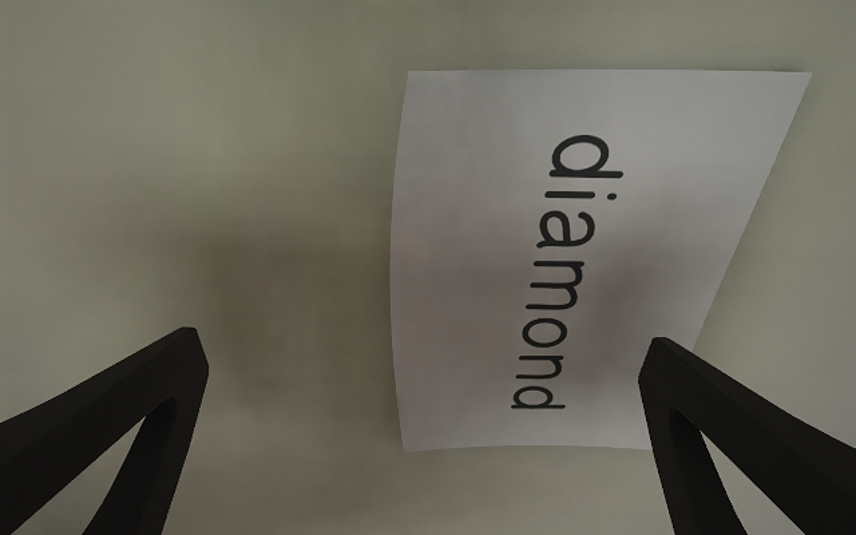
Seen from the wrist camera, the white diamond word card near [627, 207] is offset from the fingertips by 5.0 centimetres right.
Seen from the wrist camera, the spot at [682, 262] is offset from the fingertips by 6.9 centimetres right.
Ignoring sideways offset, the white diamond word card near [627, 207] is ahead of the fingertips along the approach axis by 3.1 centimetres.
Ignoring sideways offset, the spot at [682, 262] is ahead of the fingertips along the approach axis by 3.1 centimetres.
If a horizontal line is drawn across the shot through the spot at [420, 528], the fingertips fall above it.
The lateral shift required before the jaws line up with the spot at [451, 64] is 0.5 centimetres right.
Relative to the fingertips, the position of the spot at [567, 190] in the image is higher.
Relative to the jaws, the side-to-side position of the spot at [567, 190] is 3.5 centimetres right.
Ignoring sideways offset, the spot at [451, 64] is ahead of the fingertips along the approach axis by 3.4 centimetres.
